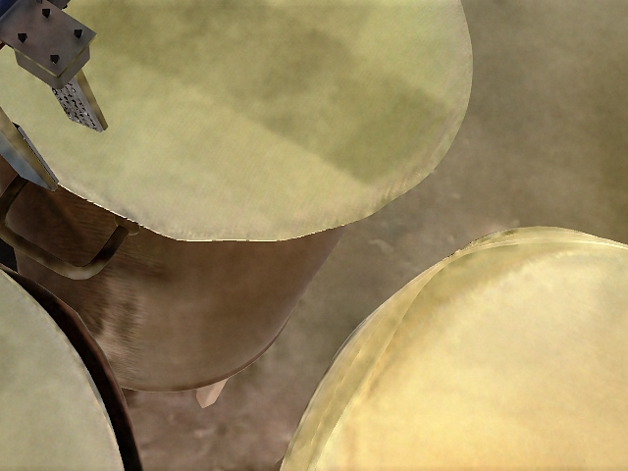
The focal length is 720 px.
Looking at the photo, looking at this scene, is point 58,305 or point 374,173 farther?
point 374,173

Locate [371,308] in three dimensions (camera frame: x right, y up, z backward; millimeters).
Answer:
(108, -137, -1342)

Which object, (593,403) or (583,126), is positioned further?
(583,126)

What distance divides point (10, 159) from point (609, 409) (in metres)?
0.360

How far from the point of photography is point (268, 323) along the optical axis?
2.718ft

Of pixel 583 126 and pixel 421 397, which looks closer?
pixel 421 397

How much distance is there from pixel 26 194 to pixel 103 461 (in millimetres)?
303

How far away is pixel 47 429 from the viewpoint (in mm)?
366

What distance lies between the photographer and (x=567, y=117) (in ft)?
5.572

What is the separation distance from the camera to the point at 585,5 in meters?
1.897

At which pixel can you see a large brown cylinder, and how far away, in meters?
(91, 382), 0.390 meters

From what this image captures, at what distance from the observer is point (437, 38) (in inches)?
22.74

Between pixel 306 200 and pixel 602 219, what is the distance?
4.210 ft

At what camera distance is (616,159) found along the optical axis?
1.681 m

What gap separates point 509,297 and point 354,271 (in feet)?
3.099

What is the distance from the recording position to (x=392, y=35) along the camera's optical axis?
0.557 metres

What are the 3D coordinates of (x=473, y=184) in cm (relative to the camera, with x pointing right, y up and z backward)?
(34.1, 10.8, -153.3)

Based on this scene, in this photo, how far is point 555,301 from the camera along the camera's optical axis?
0.431 meters
